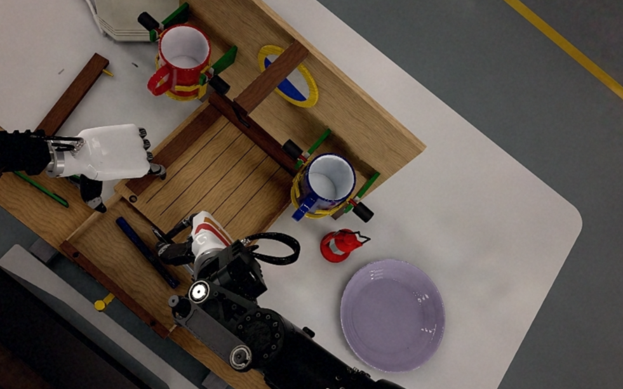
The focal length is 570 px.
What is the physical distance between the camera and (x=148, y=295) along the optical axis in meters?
0.943

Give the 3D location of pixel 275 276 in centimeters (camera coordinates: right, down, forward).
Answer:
(-6.4, 14.5, 100.9)

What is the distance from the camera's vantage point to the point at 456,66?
2114mm

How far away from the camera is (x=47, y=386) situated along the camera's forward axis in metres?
0.541

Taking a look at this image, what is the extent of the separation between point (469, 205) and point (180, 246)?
2.027 feet

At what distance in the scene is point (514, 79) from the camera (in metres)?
2.166

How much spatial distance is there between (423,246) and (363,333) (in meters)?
0.206

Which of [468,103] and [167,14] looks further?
[468,103]

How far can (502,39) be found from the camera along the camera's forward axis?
86.70 inches

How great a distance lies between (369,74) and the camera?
116.8 centimetres

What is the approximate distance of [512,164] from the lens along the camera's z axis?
3.922 feet

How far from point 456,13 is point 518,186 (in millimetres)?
1210

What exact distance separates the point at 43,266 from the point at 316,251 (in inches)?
33.97

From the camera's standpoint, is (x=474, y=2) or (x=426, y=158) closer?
(x=426, y=158)

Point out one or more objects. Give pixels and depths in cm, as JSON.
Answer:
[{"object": "blue mug", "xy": [327, 176], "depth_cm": 88.5}, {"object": "holder", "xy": [288, 148], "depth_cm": 80.1}, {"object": "purple plate", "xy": [392, 323], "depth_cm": 103.4}, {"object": "red mug", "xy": [191, 47], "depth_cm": 85.3}, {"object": "lamp", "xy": [334, 242], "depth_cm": 98.0}, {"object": "blue pen", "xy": [138, 242], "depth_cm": 94.8}]

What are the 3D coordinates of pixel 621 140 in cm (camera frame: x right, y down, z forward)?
(118.9, -20.7, 221.3)

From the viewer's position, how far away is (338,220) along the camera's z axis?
3.500 feet

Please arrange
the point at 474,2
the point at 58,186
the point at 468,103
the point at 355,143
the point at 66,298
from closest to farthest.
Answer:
the point at 355,143 → the point at 58,186 → the point at 66,298 → the point at 468,103 → the point at 474,2
